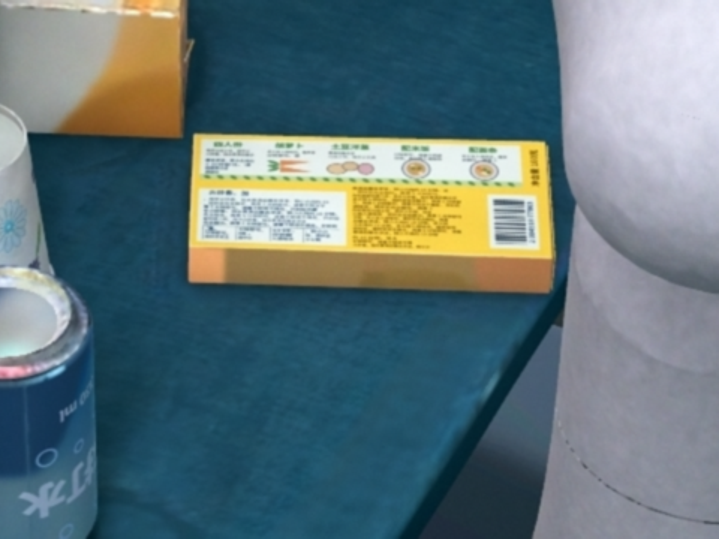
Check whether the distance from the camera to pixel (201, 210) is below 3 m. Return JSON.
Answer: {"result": true}
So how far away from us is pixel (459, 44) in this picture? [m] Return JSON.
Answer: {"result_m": 1.63}
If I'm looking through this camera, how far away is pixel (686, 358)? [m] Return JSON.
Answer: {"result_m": 1.14}
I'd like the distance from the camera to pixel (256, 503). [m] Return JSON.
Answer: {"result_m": 1.41}
